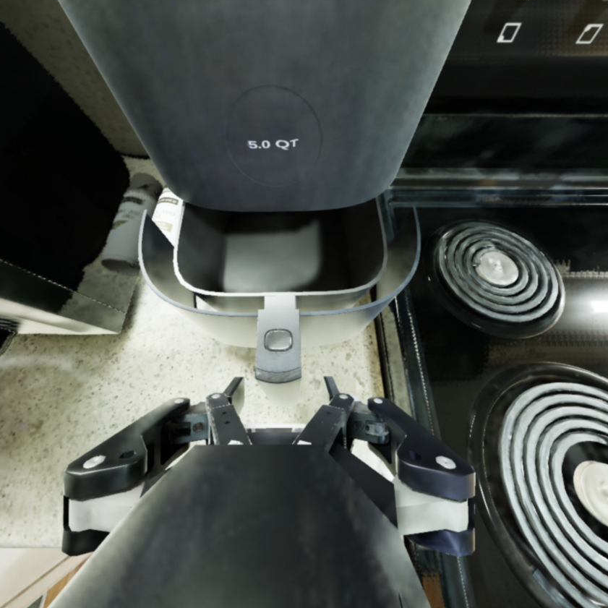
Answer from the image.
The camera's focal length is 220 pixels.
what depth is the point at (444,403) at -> approximately 257 millimetres
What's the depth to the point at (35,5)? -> approximately 176 millimetres
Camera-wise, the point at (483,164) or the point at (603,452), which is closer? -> the point at (603,452)
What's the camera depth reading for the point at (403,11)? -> approximately 101 millimetres
